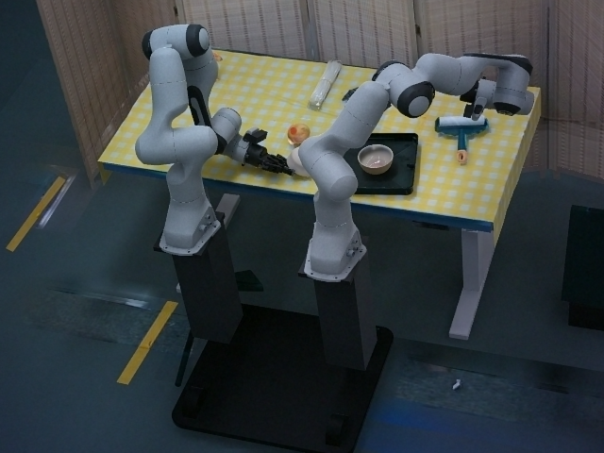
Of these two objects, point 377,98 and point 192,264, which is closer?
point 377,98

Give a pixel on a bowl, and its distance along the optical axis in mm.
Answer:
(375, 153), 4468 mm

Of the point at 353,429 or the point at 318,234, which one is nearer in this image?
the point at 318,234

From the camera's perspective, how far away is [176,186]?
164.19 inches

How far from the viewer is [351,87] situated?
4.788 meters

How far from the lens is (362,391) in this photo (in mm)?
4622

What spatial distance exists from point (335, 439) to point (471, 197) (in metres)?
0.931

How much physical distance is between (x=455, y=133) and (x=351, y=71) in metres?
0.547

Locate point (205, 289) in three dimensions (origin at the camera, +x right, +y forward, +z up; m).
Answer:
(-0.326, 4.465, -0.212)

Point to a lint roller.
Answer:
(453, 128)

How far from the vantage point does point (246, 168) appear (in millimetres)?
4531

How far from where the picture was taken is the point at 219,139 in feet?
14.266

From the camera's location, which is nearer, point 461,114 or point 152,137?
point 152,137

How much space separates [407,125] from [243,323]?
3.184 feet

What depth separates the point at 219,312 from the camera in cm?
453.0

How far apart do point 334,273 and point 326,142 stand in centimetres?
43.0

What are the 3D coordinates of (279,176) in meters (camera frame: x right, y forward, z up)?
(-0.075, 4.485, 0.171)

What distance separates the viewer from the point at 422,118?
4619 millimetres

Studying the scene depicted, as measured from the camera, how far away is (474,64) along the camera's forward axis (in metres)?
3.944
